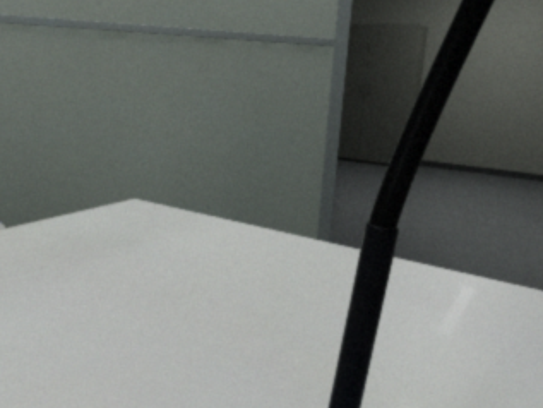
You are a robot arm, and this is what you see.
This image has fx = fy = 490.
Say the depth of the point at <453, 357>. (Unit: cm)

Estimated at 37.6 cm.

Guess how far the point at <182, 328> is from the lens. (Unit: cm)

It's about 38.1 cm away.

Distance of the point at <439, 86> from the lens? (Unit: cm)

Depth: 17.7 cm.

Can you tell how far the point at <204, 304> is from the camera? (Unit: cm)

It's roughly 42.5 cm from the lens.

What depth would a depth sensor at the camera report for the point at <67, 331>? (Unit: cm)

Roughly 36.1 cm.

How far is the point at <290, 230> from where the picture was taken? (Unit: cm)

Maybe 128.1 cm.

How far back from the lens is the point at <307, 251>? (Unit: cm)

Maybe 58.4 cm.

